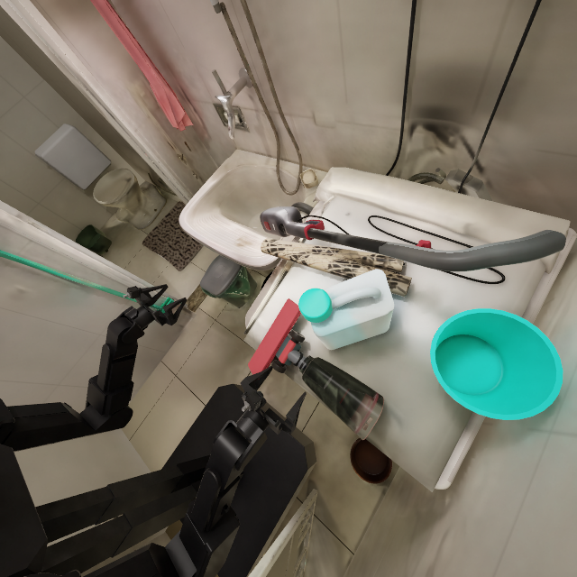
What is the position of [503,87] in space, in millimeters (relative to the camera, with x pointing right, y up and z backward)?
(411, 384, -487)

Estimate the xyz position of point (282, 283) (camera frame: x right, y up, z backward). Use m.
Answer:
(-0.017, 0.015, -0.746)

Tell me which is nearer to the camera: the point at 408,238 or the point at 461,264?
the point at 461,264

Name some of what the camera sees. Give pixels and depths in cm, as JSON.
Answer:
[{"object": "handheld vacuum cleaner", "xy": [349, 404], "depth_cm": 50.6}, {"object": "turquoise tub", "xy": [471, 348], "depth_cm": 53.0}, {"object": "jug", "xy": [367, 307], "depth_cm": 47.6}, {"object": "pink cloth", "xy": [141, 57], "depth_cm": 89.7}]

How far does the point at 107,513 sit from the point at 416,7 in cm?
136.0

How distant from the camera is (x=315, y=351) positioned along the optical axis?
0.649 m

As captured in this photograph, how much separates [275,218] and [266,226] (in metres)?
0.091

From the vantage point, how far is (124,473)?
1.440 metres

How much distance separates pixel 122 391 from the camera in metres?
0.767

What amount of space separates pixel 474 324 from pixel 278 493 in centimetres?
112.6

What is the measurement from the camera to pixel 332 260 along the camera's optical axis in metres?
0.655

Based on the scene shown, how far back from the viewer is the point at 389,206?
0.691m

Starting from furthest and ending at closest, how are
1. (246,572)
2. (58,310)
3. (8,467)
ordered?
(58,310) → (246,572) → (8,467)

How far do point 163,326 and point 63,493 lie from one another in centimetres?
90.9

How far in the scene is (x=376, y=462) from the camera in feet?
4.101

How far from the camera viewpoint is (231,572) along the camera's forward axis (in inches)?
41.47

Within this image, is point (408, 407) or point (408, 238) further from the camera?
point (408, 238)

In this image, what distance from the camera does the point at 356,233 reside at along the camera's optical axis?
704 mm
